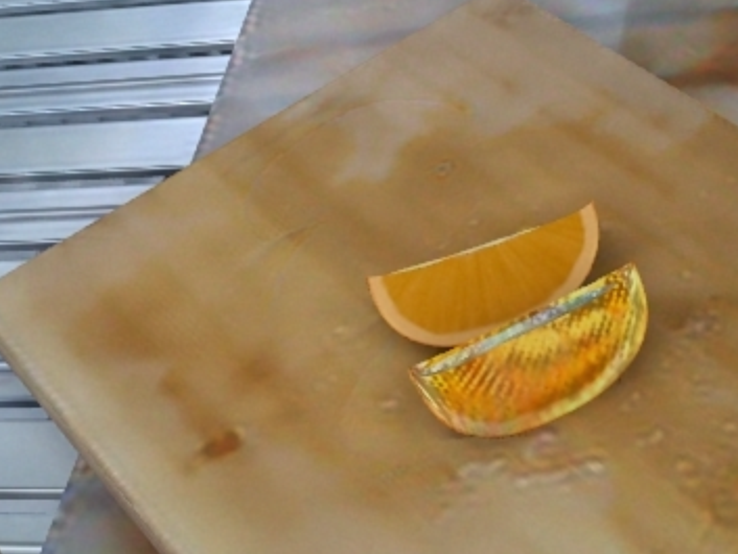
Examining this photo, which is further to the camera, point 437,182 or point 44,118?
point 44,118

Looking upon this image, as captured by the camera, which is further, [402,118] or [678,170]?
[402,118]

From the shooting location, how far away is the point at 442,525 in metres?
0.524

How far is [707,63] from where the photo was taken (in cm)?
68.1

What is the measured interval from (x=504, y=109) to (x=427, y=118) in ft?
0.092

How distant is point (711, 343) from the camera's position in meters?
0.552

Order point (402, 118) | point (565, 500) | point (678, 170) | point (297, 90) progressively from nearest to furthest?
point (565, 500) → point (678, 170) → point (402, 118) → point (297, 90)

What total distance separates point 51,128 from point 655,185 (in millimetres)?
263

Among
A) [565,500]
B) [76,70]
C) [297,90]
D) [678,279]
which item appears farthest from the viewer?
[76,70]

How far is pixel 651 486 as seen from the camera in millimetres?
517

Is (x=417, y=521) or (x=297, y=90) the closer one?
(x=417, y=521)

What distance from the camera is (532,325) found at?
21.12 inches

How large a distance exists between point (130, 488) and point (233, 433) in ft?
0.114

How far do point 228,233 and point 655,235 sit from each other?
0.148 meters

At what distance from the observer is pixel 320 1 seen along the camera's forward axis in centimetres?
77.3

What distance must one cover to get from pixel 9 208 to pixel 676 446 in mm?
304

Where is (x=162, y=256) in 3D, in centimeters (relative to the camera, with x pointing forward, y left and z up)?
(64.4, 7.1, 0.7)

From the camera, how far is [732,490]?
0.509 m

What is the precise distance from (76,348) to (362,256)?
99mm

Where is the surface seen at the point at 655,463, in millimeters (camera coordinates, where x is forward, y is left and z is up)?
(523, -80, -52)

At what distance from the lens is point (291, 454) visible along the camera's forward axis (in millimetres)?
559

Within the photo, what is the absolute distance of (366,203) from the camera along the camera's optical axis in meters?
0.638

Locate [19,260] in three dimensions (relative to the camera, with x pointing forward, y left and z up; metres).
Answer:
(0.692, 0.128, 0.006)
